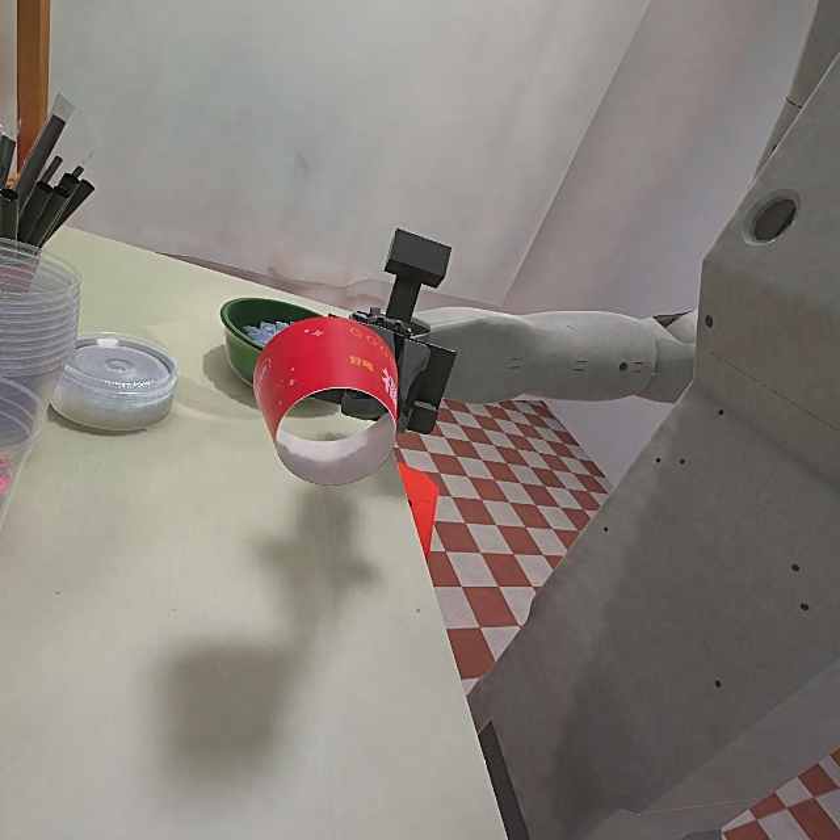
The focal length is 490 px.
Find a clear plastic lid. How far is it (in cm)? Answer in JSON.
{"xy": [96, 365], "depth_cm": 43.8}
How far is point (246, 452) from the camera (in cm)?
48.0
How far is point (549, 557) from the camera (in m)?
1.82
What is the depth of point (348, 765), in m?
0.28
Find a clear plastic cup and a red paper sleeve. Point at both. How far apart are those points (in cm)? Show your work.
Clear plastic cup: pixel (59, 288), depth ~ 36.2 cm
Red paper sleeve: pixel (349, 365), depth ~ 23.8 cm
Difference across the image ~ 24.2 cm
Depth difference = 36.2 - 23.8 = 12.4 cm
Total distance = sqrt(difference across the image**2 + depth difference**2) = sqrt(24.2**2 + 12.4**2) = 27.2 cm
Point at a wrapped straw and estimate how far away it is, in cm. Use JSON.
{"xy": [33, 171], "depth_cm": 47.5}
